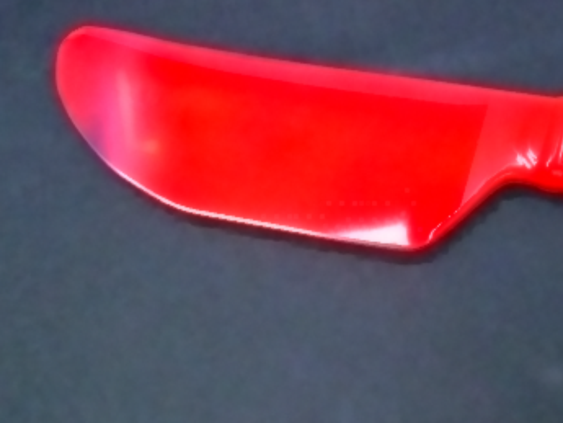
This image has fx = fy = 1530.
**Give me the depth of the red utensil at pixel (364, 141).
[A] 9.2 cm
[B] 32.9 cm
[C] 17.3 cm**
B

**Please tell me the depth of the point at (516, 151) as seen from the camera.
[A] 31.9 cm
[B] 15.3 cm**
A

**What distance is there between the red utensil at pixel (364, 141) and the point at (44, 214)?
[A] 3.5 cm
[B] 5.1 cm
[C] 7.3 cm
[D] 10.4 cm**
C

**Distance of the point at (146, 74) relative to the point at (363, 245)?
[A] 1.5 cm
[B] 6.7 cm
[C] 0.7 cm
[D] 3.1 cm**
B

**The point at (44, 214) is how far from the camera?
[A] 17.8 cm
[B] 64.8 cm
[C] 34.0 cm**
C

